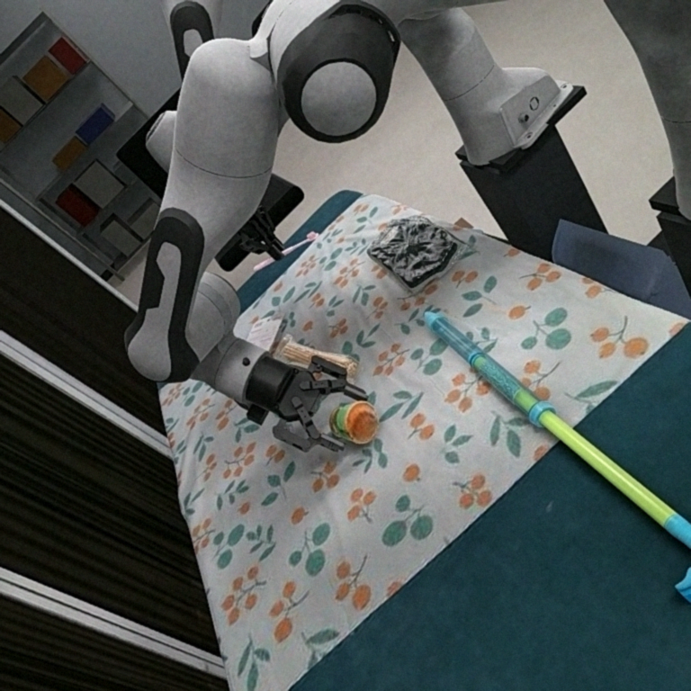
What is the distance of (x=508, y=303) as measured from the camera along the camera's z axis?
2.727 ft

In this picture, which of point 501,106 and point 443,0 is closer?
point 443,0

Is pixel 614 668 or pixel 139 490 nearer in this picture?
pixel 614 668

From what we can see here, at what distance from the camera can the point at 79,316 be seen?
6.761 feet

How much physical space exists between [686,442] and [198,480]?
2.630 feet

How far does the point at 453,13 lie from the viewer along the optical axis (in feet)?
3.19

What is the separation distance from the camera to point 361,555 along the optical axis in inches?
28.28

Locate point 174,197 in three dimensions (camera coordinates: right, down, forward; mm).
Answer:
(-186, -161, 617)

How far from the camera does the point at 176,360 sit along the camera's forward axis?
71.5cm

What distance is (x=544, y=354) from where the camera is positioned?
2.405 ft

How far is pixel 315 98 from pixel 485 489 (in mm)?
460

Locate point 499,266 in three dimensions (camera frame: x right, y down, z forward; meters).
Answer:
(0.243, -0.124, 0.895)

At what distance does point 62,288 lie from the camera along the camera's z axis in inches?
81.14

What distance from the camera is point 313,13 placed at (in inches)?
19.42

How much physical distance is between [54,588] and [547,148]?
129.3 cm

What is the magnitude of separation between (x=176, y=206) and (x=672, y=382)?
56.4cm

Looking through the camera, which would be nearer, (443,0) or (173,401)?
(443,0)
